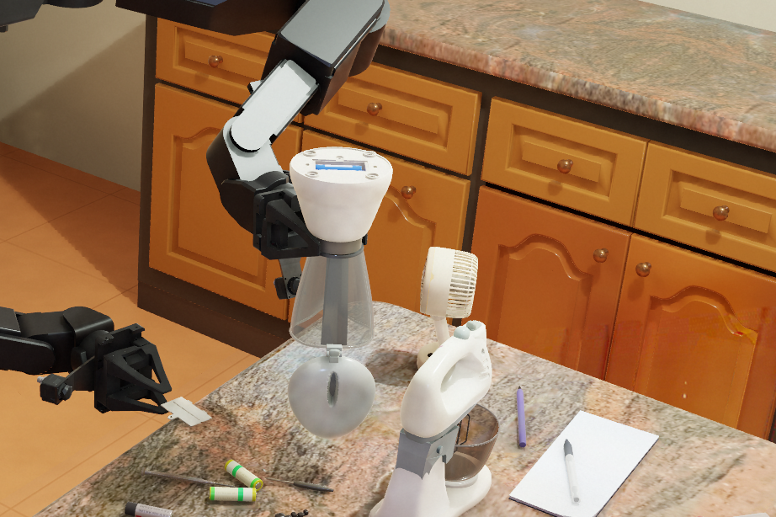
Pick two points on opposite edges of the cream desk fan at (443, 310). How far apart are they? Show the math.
True size ≈ 6.1 cm
Endpoints: (420, 307), (469, 314)
Size in the image = √((469 − 420)² + (314 − 307)²) = 49 px
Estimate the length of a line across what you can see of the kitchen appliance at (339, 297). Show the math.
True size ≈ 31.7 cm
Endpoints: (338, 437), (341, 147)
Size in the image = √((341 − 338)² + (437 − 147)²) = 290 px
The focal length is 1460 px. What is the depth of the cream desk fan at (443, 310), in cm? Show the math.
Depth = focal length × true size ÷ size in the image = 1460 × 6.1 ÷ 49 = 181.8 cm
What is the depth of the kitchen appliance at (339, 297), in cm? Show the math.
Depth = focal length × true size ÷ size in the image = 1460 × 31.7 ÷ 290 = 159.6 cm
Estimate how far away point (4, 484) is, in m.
3.03
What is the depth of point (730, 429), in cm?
177.1
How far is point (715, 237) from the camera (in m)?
2.79
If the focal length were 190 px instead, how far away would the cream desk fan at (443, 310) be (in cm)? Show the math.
Depth = focal length × true size ÷ size in the image = 190 × 6.1 ÷ 49 = 23.7 cm
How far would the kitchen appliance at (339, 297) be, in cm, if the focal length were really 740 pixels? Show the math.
Depth = focal length × true size ÷ size in the image = 740 × 31.7 ÷ 290 = 80.9 cm
